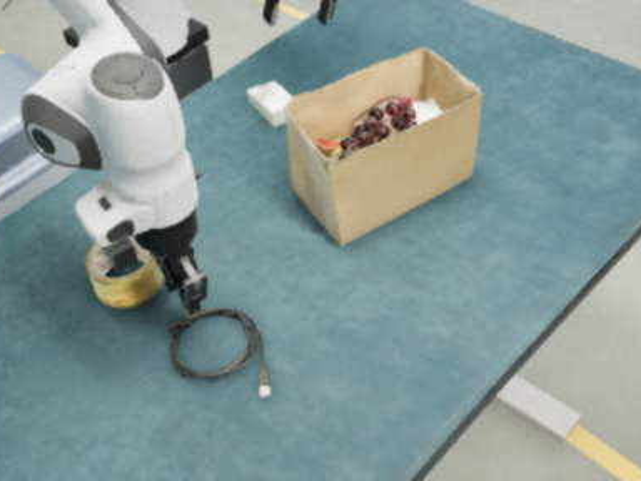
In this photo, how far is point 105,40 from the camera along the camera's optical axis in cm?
94.4

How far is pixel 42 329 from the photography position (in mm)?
1140

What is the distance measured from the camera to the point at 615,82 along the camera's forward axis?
4.638ft

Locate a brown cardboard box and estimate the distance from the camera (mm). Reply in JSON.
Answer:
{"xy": [336, 202], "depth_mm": 1152}

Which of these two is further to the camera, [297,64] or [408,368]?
[297,64]

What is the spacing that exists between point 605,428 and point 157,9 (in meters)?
1.208

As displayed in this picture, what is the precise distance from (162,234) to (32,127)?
0.177 meters

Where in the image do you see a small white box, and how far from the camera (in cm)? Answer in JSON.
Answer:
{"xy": [276, 97], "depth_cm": 140.2}

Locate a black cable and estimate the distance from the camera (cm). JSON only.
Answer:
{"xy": [264, 391], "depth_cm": 104.5}

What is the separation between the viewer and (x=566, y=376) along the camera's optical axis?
1929mm

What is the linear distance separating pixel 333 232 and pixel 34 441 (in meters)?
0.465

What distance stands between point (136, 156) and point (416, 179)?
45.7cm

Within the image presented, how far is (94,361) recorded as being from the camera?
1099 mm

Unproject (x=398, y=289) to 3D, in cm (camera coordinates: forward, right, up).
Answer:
(114.9, 10.0, -6.4)

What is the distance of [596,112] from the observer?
1.366 m

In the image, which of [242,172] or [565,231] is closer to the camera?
[565,231]

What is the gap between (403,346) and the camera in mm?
1086

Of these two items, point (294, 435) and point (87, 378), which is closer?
point (294, 435)

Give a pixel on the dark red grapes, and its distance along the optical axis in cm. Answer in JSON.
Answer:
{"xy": [378, 129], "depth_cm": 117.8}

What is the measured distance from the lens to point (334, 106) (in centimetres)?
122.1

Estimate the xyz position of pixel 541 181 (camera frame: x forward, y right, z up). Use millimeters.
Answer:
(1270, 315, 84)
